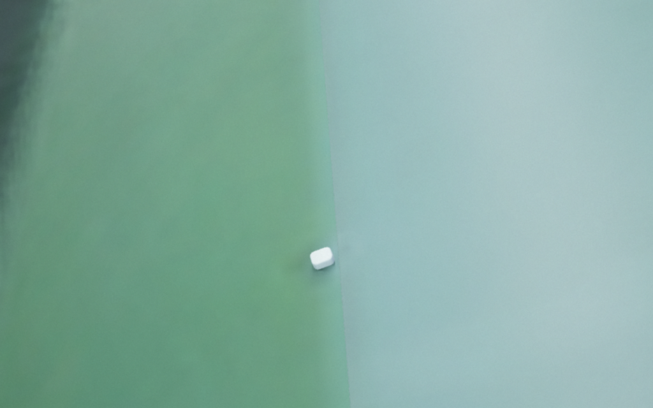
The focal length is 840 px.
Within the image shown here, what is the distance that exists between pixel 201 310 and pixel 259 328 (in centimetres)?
2.4

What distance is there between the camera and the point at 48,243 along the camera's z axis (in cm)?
32.1

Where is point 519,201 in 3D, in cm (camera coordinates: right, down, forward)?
(6.1, -0.1, 26.5)

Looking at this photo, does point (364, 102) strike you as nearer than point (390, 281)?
No

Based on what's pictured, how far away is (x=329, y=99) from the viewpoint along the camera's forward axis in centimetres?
32.3

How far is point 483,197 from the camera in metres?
0.27

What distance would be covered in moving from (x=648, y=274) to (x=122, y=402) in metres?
0.16

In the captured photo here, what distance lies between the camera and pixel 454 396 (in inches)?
9.02

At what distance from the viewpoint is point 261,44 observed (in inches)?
14.35

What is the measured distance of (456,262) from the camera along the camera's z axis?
25.7cm

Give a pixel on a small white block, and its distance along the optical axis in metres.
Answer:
[326, 255], 0.274 metres

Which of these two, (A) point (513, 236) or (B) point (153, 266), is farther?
(B) point (153, 266)

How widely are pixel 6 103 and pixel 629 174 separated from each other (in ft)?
0.91

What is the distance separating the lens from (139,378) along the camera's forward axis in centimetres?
26.8

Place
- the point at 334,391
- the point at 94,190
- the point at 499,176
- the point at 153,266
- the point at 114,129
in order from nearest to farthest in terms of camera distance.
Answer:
1. the point at 334,391
2. the point at 499,176
3. the point at 153,266
4. the point at 94,190
5. the point at 114,129

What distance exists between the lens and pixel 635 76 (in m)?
0.29

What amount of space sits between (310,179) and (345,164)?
1.5 centimetres

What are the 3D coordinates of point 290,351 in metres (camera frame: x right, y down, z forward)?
(-0.011, 0.045, 0.258)
